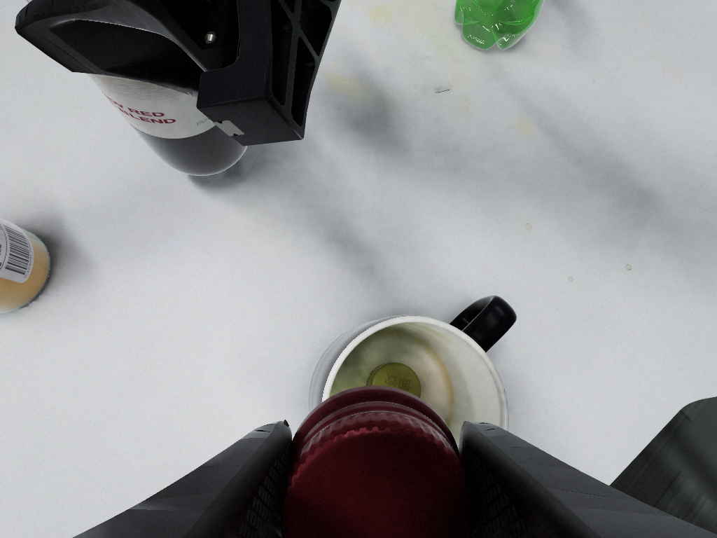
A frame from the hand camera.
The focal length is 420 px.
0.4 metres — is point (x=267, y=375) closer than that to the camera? yes
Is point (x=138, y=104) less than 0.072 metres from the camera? no
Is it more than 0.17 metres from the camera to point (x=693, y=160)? yes
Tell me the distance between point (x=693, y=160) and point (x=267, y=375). 0.359 metres
